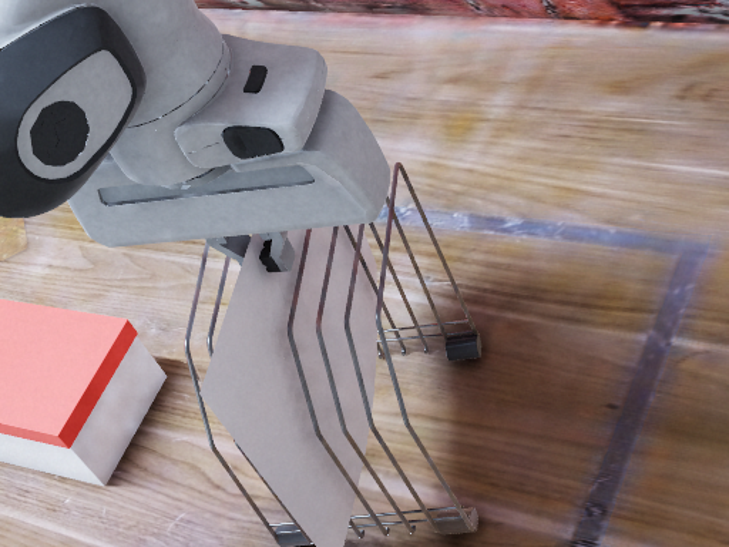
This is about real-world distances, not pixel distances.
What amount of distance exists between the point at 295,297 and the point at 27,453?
36.7 centimetres

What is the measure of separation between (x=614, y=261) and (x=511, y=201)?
0.397 ft

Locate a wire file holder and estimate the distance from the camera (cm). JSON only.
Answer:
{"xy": [459, 352], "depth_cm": 103.8}

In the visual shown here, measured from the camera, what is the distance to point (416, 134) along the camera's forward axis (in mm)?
1237

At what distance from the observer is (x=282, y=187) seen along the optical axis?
0.753 meters

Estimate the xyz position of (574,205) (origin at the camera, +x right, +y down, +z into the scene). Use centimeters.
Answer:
(17.8, -5.7, 111.3)

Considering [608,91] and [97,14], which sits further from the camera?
[608,91]

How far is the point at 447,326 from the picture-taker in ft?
3.524

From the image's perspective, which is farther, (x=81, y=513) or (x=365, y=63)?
(x=365, y=63)

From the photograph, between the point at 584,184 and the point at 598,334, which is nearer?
the point at 598,334

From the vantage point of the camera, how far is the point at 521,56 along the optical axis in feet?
4.131

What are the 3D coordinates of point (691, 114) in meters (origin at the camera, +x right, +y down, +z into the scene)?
(0.283, -0.137, 1.136)

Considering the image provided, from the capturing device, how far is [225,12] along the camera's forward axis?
1.475m

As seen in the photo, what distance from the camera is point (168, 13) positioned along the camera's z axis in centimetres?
66.9

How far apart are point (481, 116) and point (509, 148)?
2.23 inches

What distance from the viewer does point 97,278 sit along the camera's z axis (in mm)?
1257

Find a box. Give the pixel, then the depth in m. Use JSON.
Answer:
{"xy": [114, 402], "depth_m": 1.084}

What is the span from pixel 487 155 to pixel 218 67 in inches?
20.31

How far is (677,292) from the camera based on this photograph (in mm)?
1020
